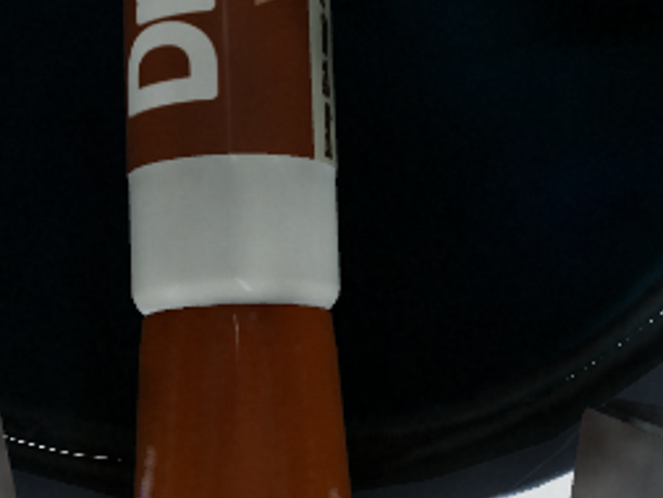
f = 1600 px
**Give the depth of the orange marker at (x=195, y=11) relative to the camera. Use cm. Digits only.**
12.4

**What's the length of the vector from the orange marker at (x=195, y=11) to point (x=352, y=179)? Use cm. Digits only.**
4.2

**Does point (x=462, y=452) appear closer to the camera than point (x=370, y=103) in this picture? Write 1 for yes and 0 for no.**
1

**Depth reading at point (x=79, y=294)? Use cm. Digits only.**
14.9

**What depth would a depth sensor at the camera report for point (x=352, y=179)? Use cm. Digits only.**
16.3

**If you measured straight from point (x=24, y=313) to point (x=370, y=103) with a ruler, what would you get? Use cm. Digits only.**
4.7

